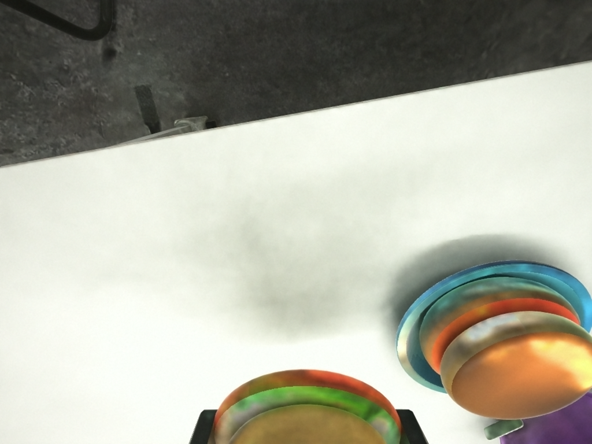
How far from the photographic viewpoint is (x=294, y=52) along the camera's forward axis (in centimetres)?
77.9

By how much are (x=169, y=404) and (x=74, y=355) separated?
6.9cm

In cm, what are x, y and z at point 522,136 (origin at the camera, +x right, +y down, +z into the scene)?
(9.4, -3.6, 11.6)

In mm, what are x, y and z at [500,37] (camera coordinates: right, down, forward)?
(561, -507, 767)

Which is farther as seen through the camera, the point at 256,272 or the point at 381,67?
the point at 381,67

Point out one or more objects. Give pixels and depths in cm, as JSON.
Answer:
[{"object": "orange-brown disc", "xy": [484, 370], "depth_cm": 11.8}]

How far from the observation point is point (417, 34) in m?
0.763

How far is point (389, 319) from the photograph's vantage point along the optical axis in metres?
0.160

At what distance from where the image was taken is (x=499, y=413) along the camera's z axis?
5.24 inches

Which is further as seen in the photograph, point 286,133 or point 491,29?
point 491,29

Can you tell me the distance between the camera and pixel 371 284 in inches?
5.87

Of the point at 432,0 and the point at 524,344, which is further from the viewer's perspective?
the point at 432,0

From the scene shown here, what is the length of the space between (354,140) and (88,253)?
13.9 centimetres

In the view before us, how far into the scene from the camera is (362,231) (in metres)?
0.135

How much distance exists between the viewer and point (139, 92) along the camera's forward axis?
2.693ft

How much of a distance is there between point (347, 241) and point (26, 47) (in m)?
1.109

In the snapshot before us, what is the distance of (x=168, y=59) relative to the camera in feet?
2.575

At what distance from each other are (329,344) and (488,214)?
0.111 meters
